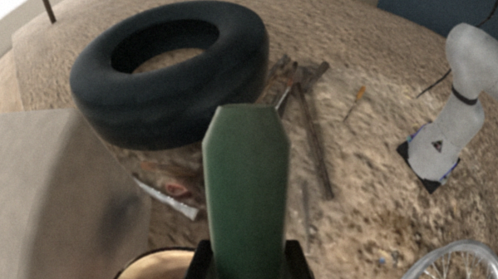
Reaching the large black tyre at pixel (176, 104) means the fingers travel 14.6 centimetres to the left, 10.8 centimetres up and 34.7 centimetres forward.
The gap between the jaw tips and the whitish-grey flared bar at pixel (187, 212) is about 40.0 centimetres.
The straight-line distance between the gripper tips and the dark metal rod at pixel (327, 187) is 43.5 centimetres.
